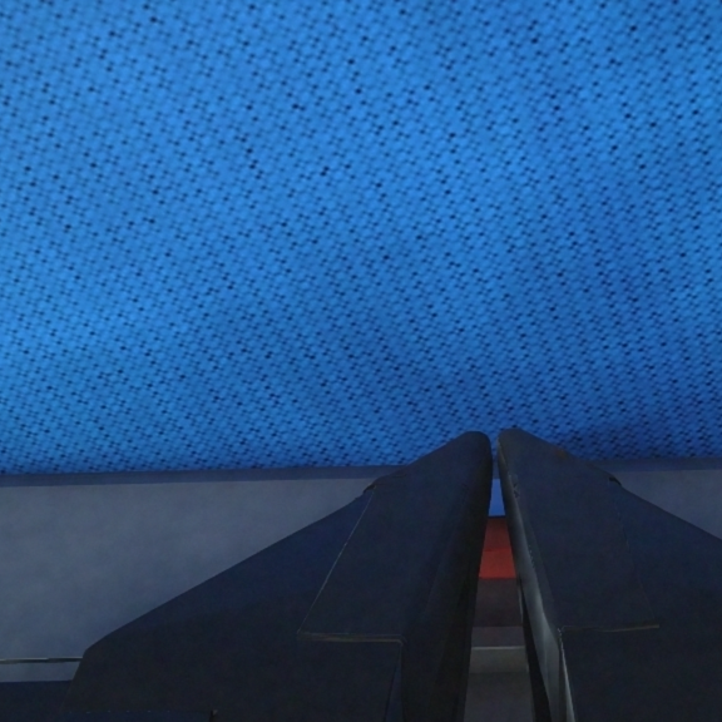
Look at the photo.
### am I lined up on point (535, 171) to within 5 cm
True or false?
True

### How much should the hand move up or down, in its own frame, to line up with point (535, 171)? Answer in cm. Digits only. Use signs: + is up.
2.3

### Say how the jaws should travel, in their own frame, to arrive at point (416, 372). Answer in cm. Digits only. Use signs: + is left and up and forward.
[1.4, -2.0, 5.2]

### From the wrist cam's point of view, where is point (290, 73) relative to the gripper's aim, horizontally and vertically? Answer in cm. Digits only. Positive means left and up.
[3.1, 4.1]

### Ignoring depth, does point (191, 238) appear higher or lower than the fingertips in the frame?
Higher

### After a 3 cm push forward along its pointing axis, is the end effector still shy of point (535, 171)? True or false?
True

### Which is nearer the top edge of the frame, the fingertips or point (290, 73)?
Point (290, 73)

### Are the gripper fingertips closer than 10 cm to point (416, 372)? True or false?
True

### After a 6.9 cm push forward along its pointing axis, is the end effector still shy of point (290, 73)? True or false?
False

